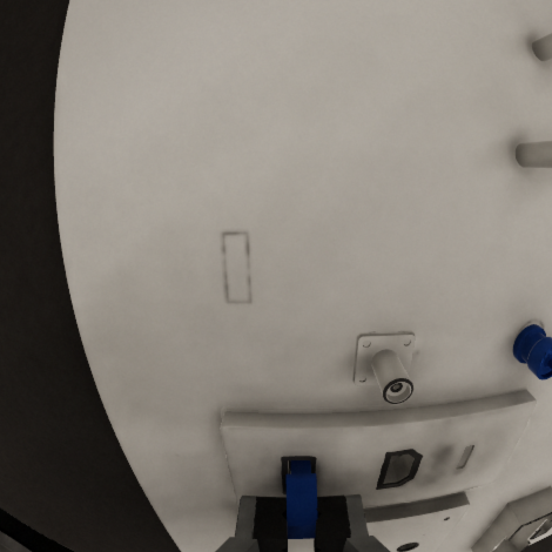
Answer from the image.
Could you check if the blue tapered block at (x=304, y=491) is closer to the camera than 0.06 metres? No.
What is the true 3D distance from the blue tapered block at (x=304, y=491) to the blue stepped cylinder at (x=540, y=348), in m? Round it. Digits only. 0.09
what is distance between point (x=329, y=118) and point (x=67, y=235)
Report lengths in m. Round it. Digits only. 0.08
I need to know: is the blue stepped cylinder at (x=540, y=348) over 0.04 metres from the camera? Yes.
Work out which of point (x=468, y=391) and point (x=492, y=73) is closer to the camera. point (x=492, y=73)
